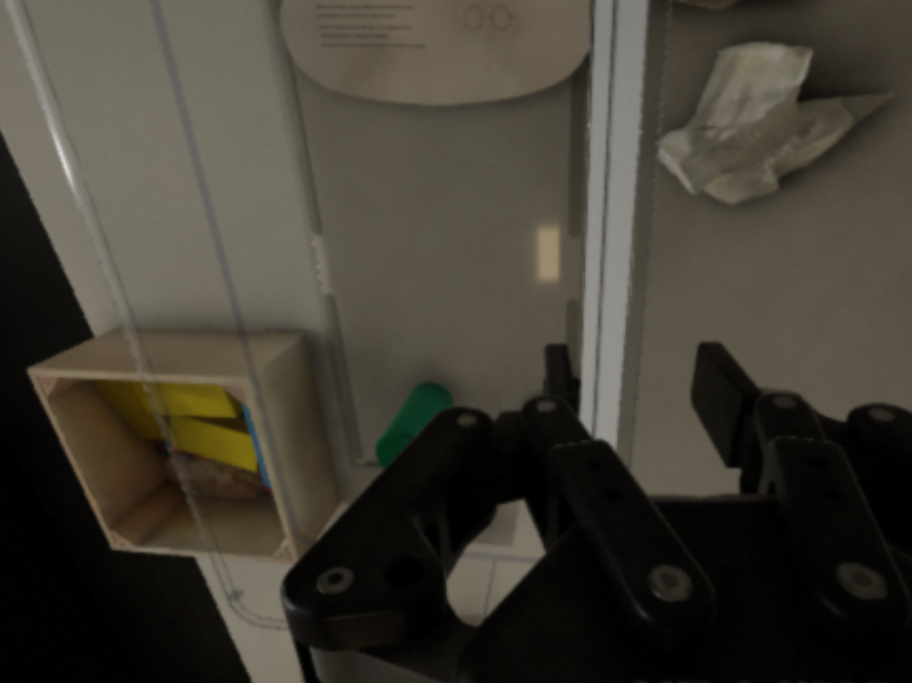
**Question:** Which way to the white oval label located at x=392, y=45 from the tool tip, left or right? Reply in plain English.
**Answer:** Left.

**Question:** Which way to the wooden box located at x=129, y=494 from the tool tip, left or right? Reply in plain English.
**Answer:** Left.

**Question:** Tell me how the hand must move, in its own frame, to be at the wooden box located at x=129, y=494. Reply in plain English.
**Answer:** It's 298 mm to the left, 156 mm down and 129 mm forward in the gripper's frame.

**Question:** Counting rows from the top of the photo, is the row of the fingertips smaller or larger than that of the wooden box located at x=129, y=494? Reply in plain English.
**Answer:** The row number is smaller for the fingertips.

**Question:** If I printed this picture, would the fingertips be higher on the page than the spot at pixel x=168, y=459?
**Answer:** Yes.

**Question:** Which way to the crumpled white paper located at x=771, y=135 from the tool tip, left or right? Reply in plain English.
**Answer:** Right.

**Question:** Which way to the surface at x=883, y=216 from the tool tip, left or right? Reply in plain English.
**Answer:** Right.

